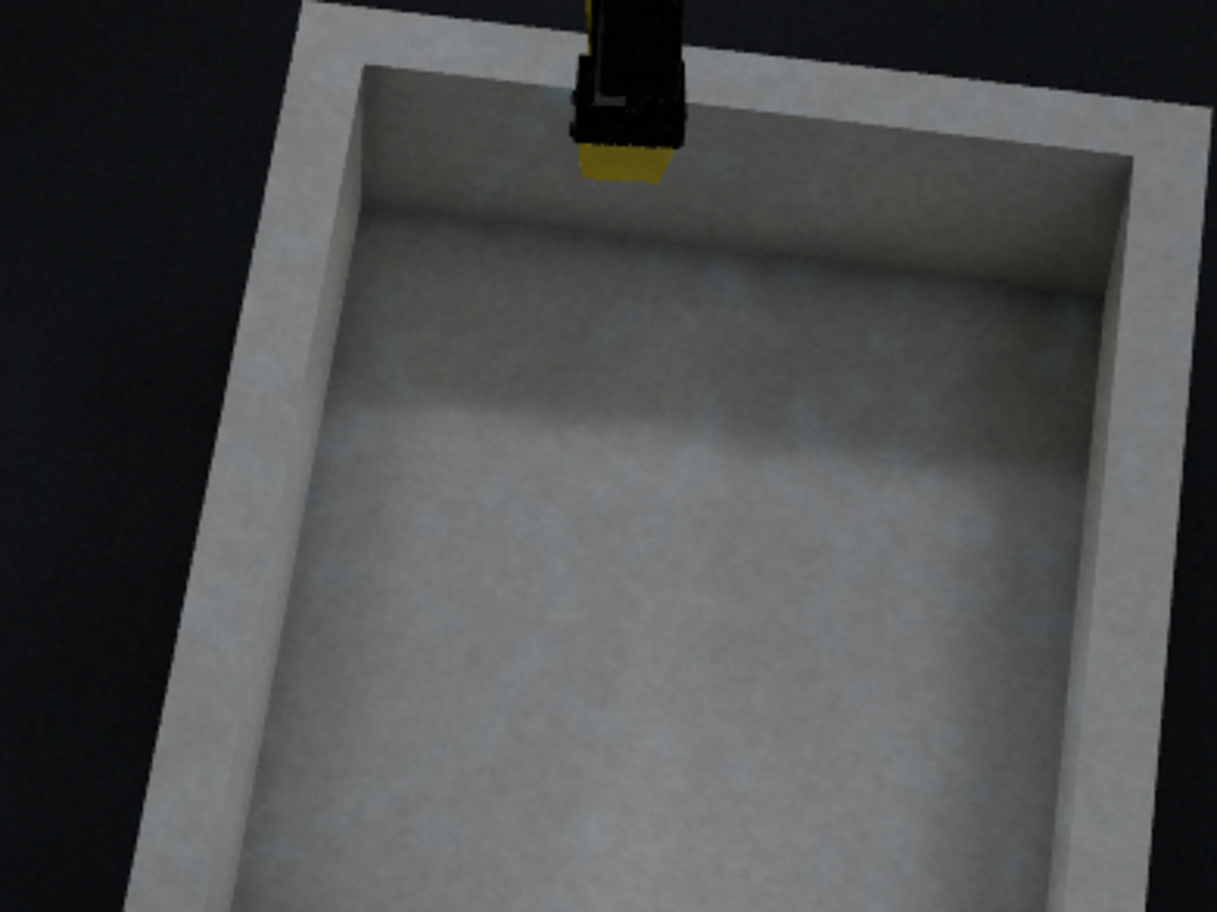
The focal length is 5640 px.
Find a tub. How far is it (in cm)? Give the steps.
Location: (459, 810)
Endpoints: (196, 543), (1166, 658)
Size in pixels = sqrt((1166 - 196)^2 + (658 - 543)^2) = 977 px
Real size ≈ 27.7 cm
Distance from the camera = focal length * real size / size in pixels = 5640 * 27.7 / 977 = 159.9 cm
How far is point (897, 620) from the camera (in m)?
1.683
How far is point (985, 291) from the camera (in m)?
1.749
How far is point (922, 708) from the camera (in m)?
1.666
